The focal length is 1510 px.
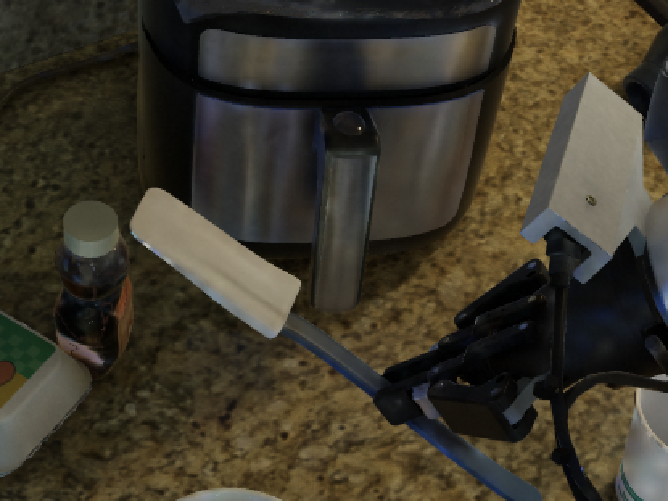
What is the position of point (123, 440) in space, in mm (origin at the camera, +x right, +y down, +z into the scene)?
(-147, 132, 1050)

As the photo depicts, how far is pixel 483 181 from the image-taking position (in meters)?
1.240

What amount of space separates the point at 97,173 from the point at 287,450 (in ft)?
0.966

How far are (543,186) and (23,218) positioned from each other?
0.587m

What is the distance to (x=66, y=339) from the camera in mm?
1037

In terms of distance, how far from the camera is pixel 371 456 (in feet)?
3.482

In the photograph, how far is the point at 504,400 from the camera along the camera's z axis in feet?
2.418

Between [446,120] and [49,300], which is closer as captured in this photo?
[446,120]

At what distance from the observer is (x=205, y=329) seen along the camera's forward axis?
1.118 m

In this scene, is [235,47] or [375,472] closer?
[235,47]

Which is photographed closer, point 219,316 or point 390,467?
point 390,467

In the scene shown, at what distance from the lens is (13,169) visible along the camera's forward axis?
1.199 meters

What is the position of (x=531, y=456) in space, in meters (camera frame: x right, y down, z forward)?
(0.141, 0.146, 1.074)

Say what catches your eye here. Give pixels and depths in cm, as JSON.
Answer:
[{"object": "brown syrup bottle", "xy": [98, 313], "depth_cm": 102.1}, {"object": "spatula", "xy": [210, 252], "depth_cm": 81.6}]

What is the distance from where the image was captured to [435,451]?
1069 millimetres

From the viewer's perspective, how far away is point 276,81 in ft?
3.262

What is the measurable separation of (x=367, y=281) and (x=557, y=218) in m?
0.511

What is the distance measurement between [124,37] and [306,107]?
358 millimetres
